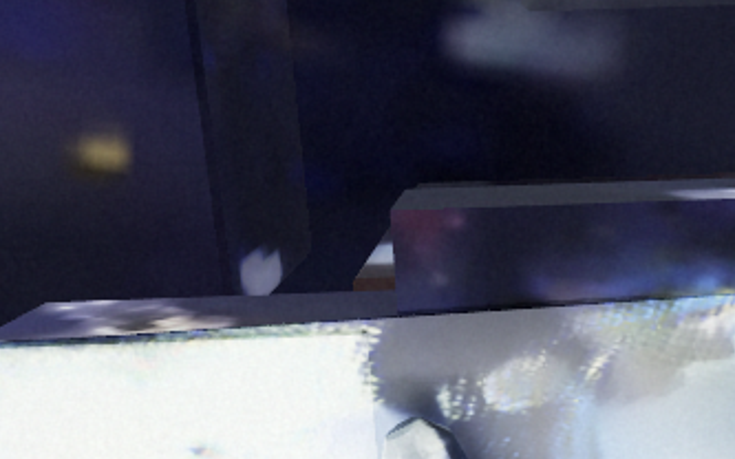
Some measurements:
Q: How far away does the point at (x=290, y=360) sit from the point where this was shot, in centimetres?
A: 25.8
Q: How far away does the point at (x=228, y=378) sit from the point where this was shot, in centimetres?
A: 26.2
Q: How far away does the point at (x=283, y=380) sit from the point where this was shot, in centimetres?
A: 26.0
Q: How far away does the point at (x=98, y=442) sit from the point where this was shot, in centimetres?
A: 27.2
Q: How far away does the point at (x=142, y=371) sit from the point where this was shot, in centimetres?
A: 26.6
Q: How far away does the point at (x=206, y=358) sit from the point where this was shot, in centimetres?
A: 26.2
